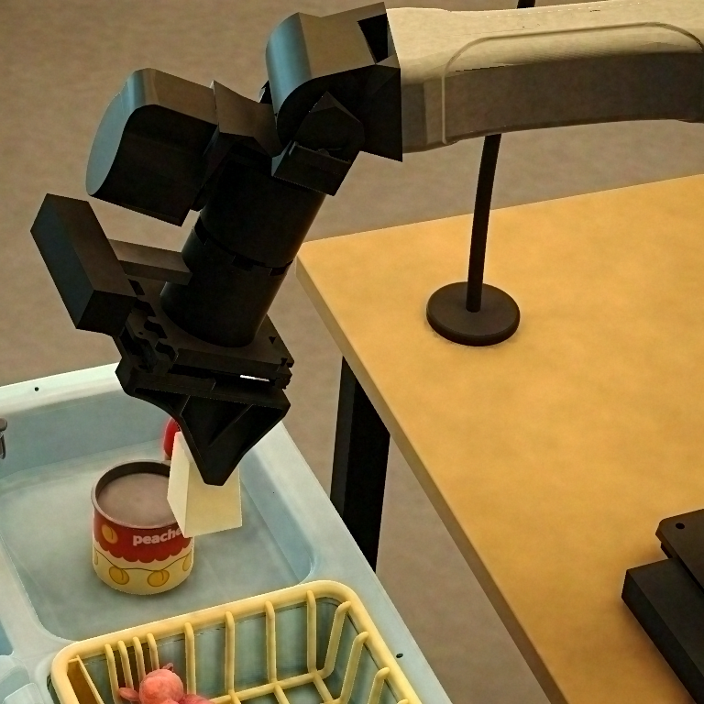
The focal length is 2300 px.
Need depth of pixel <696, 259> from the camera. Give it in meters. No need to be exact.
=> 1.8 m or so.
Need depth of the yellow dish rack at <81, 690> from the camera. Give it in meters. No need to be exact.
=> 1.3 m or so.
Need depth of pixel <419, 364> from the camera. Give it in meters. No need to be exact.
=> 1.7 m or so.
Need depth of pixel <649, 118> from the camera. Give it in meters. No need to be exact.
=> 1.2 m or so.
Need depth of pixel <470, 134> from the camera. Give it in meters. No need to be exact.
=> 1.2 m or so.
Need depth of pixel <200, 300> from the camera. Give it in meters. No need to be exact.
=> 1.2 m or so.
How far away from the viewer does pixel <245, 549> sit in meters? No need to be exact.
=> Pixel <245, 549> sits about 1.5 m away.
